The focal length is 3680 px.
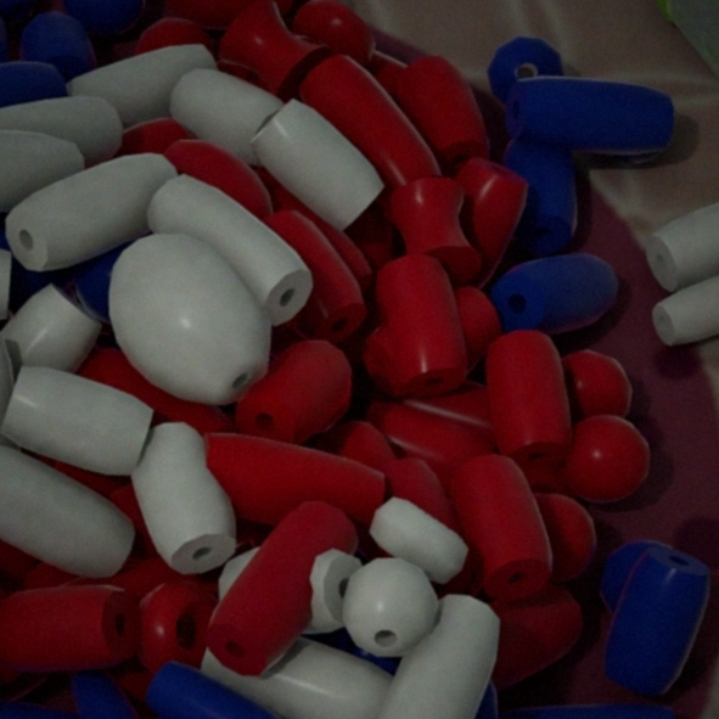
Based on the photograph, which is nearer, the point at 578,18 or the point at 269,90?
the point at 269,90

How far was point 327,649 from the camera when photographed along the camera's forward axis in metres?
0.61

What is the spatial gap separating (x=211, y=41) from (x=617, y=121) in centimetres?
8.4

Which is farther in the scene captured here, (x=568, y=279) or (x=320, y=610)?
(x=568, y=279)

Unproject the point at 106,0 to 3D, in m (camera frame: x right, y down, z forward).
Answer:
(-0.051, -0.073, 0.748)

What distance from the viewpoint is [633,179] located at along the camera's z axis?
0.74m

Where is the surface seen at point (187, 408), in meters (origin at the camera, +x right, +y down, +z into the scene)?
(-0.030, 0.008, 0.639)

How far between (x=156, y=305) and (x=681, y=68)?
0.17m

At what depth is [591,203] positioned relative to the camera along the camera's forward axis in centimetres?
73.7

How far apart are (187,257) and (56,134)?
5.1 centimetres

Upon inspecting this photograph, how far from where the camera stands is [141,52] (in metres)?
0.74

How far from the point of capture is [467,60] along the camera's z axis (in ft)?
2.50

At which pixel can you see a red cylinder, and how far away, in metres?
[511, 532], 0.632 metres

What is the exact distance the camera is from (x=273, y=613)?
0.60 m

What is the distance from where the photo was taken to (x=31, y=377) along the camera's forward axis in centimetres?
62.4

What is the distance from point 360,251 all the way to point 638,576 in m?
0.09

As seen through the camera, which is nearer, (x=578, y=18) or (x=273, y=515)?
(x=273, y=515)

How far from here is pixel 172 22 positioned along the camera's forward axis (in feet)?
2.42
